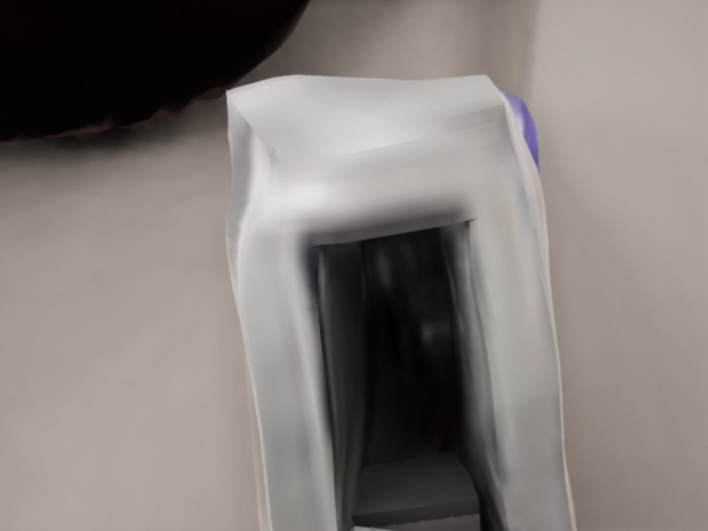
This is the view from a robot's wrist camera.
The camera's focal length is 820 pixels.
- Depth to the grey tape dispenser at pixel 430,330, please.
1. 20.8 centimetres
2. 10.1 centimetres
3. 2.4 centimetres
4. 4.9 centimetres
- 1
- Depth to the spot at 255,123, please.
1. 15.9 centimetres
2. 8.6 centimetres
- 1
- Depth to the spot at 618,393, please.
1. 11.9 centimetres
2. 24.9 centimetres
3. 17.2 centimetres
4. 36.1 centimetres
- 2
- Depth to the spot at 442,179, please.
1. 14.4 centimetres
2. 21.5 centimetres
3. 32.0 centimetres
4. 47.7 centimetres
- 1
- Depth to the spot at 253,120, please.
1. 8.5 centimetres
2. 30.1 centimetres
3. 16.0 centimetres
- 3
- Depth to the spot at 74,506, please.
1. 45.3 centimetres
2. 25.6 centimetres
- 2
